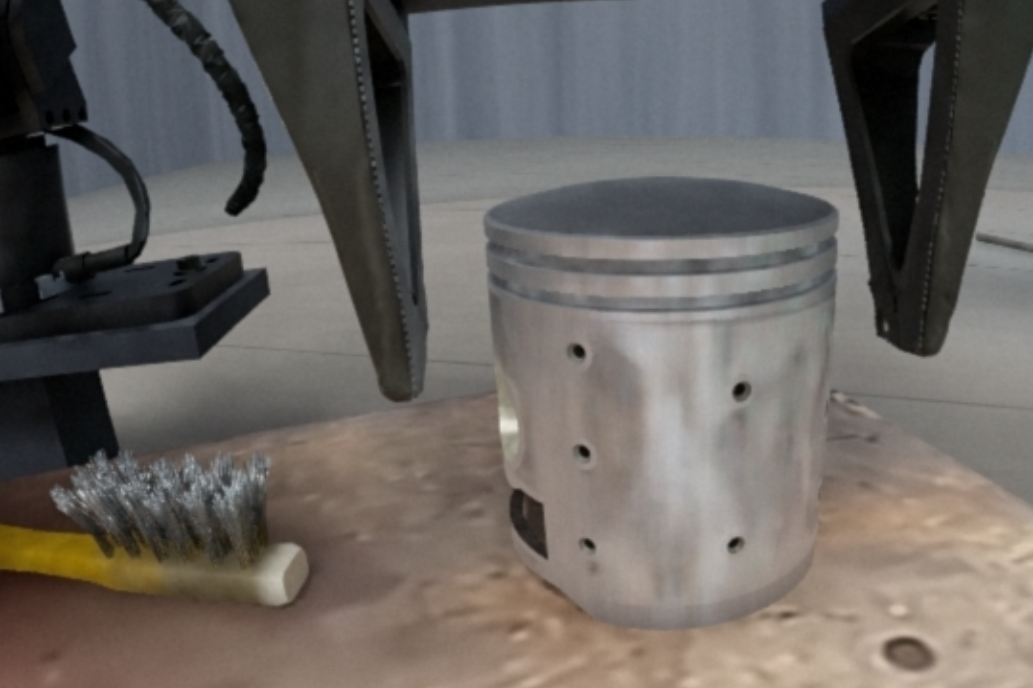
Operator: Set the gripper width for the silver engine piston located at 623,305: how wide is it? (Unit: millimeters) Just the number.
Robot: 53
